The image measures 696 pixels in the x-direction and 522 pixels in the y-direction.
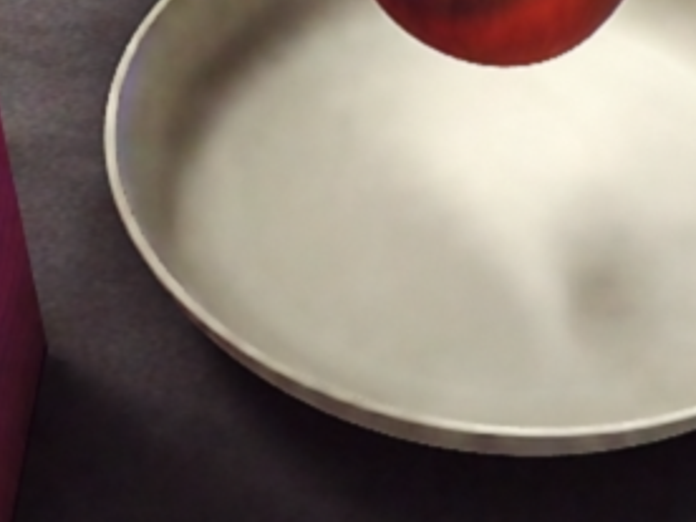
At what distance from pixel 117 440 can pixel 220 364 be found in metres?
0.030

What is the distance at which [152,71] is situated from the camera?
0.421 metres

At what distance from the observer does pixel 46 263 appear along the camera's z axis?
40.3 cm

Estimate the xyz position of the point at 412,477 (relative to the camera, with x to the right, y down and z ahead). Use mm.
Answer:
(14, 48, 361)

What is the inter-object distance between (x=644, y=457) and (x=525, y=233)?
0.070m

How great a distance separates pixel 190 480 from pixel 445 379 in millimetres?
61

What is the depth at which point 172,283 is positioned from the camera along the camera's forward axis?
36.0 centimetres

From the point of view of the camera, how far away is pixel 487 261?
1.308ft

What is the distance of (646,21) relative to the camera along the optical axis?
1.502 ft

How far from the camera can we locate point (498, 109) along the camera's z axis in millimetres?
435

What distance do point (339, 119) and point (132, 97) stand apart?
0.056 m

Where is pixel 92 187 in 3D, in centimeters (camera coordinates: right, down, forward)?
(-6.5, -1.9, 42.0)

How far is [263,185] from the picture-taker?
41.6 centimetres

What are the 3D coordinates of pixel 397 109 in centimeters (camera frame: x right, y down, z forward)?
(1.3, -4.1, 43.5)

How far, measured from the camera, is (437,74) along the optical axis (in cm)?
44.5

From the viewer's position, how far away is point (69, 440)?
1.208ft
